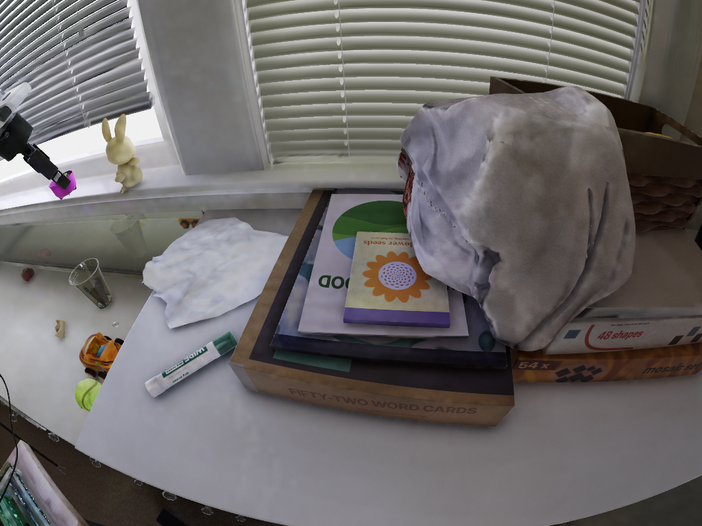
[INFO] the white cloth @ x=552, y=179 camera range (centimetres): 18.8
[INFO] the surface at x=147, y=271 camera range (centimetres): 40.7
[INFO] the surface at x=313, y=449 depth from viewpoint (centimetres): 27.0
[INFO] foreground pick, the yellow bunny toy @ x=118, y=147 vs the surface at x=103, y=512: yellow bunny toy @ x=118, y=147
